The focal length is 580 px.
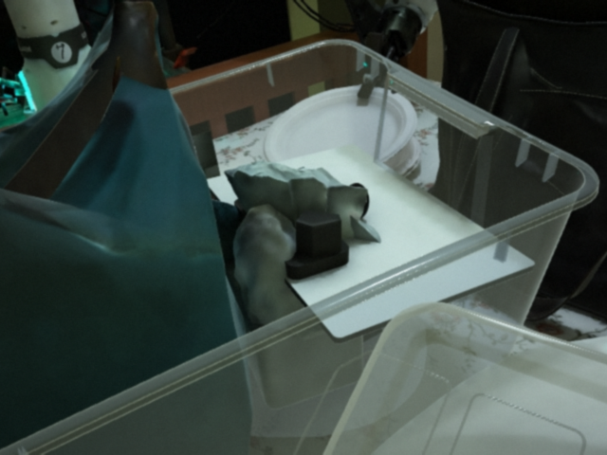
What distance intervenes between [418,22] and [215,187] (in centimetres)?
58.2

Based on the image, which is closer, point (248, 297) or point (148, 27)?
point (148, 27)

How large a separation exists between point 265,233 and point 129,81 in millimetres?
164

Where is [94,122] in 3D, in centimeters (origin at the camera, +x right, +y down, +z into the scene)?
(-20.3, -10.2, 55.7)

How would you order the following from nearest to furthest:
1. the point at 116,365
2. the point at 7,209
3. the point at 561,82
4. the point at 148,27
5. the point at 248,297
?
the point at 7,209 → the point at 116,365 → the point at 148,27 → the point at 248,297 → the point at 561,82

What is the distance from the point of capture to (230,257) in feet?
1.98

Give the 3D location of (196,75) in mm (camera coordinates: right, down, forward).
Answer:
(-203, -289, 1093)

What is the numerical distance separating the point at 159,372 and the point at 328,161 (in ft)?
1.26

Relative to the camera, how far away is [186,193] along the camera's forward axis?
0.41 meters

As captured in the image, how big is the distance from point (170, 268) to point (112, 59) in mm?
252

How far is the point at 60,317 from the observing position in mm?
331

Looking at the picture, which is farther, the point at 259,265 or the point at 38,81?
the point at 38,81

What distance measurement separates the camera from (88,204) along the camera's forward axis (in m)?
0.38

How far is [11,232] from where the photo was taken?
0.32 meters

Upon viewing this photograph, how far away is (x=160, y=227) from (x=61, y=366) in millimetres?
103

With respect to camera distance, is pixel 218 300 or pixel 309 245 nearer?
pixel 218 300

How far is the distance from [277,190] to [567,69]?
0.41 m

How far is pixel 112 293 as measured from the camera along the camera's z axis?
13.22 inches

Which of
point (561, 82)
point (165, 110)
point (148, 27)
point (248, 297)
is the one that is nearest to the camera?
point (165, 110)

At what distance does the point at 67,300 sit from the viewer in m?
0.33

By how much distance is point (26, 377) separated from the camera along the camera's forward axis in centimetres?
33.2

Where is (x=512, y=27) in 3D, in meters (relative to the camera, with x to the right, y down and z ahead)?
(0.256, -0.245, 0.721)

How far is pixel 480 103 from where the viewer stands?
0.70 meters
